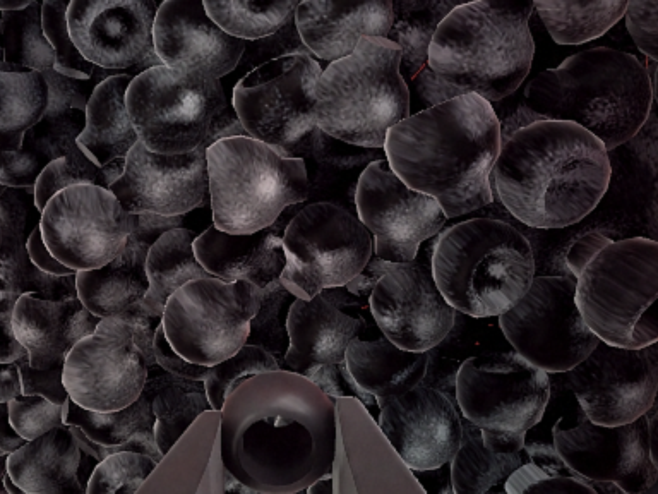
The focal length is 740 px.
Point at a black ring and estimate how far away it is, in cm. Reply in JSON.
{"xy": [314, 429], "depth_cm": 10.2}
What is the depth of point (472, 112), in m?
0.11
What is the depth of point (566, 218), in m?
0.12
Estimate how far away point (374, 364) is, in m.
0.15
